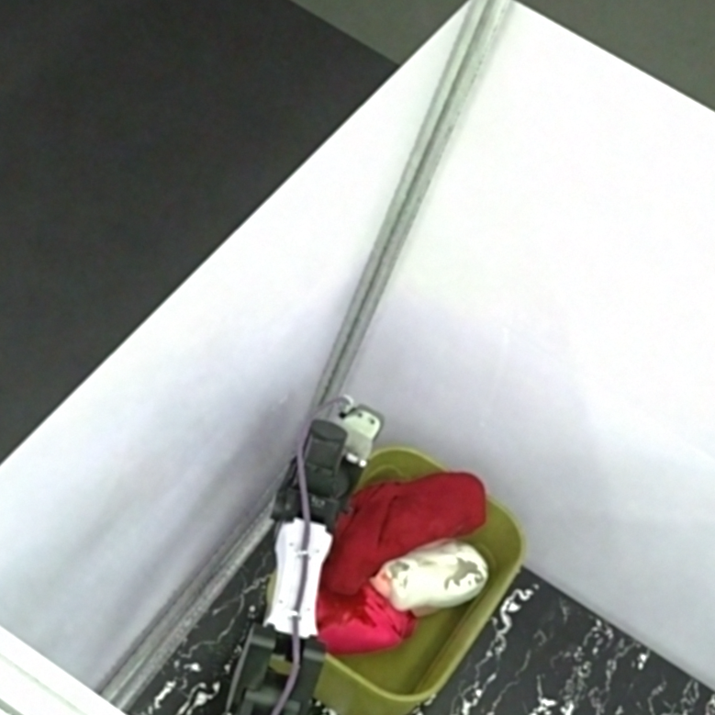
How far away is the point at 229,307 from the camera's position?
148.4cm

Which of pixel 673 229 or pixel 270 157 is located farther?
pixel 270 157

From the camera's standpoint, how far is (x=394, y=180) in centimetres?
185.2

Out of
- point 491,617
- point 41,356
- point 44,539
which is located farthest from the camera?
point 41,356

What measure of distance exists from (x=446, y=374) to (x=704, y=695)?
0.655 m

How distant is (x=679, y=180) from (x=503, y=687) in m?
0.841

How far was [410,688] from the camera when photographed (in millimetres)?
2098

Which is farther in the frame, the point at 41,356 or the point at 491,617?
the point at 41,356

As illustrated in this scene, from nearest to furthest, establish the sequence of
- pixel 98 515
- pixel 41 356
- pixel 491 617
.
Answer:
pixel 98 515 < pixel 491 617 < pixel 41 356

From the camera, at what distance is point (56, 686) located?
0.920 metres

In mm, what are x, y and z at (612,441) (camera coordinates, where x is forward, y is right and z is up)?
(2042, 361, -120)

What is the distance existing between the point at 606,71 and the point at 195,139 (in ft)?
7.280

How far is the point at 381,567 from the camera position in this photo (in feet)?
6.770

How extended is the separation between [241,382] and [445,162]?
40.0 centimetres

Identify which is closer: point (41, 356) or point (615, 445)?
point (615, 445)

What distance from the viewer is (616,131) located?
1713 mm

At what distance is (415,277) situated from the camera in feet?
6.655

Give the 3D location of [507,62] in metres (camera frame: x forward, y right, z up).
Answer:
(1.727, 0.177, 0.349)

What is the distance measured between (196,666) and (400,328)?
572mm

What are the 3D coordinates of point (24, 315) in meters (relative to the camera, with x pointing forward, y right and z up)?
(3.277, -0.762, 0.097)

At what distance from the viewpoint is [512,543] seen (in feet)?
6.989

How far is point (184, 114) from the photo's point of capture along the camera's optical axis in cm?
380.2

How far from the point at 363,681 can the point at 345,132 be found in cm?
77.7
